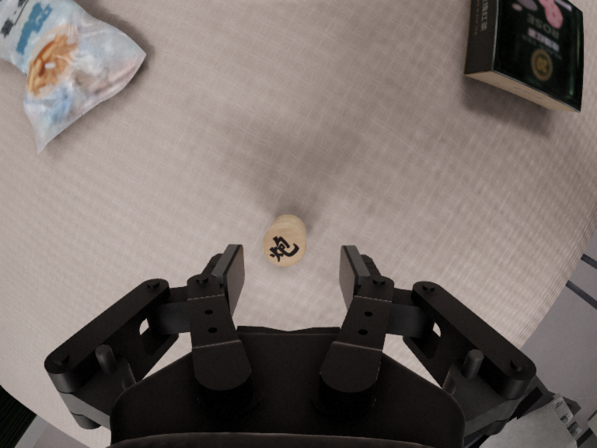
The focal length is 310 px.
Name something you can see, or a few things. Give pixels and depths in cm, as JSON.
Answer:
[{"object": "black box", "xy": [507, 51], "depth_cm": 13.7}]

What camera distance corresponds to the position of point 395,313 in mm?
108

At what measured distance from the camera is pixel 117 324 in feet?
0.27

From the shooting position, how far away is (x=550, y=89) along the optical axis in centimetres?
14.3

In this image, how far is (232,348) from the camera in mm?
66

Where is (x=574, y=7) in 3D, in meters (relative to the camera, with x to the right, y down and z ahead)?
(0.202, -0.159, 0.121)

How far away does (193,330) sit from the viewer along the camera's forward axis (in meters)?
0.07

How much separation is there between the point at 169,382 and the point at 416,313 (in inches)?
3.35

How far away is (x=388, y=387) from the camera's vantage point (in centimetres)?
6.3

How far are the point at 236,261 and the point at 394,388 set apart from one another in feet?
0.31

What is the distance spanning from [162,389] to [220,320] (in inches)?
1.01

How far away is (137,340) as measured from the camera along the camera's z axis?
8.8cm

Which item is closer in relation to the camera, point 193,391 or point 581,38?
point 193,391

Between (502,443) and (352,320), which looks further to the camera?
(502,443)

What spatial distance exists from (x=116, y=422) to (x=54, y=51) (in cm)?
21.2

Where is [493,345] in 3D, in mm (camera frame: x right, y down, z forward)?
(56, 35, 72)

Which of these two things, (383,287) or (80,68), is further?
(80,68)

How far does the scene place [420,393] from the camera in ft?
0.20
